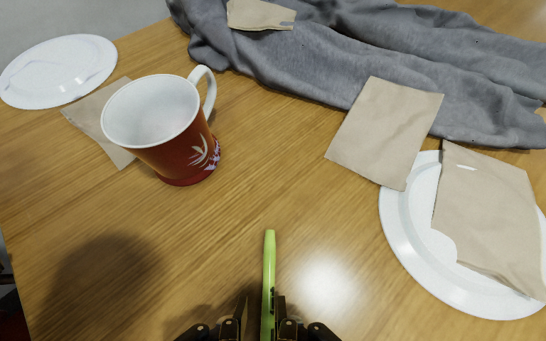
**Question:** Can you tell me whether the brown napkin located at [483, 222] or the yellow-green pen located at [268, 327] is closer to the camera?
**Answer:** yellow-green pen

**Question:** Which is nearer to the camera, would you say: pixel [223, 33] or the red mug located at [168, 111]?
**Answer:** red mug located at [168, 111]

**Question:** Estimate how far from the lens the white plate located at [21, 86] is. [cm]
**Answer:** 32.1

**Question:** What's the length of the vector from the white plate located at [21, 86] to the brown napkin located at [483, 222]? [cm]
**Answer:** 65.8

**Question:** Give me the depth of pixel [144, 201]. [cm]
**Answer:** 25.2

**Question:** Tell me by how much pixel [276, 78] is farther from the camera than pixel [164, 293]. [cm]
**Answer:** 9.5

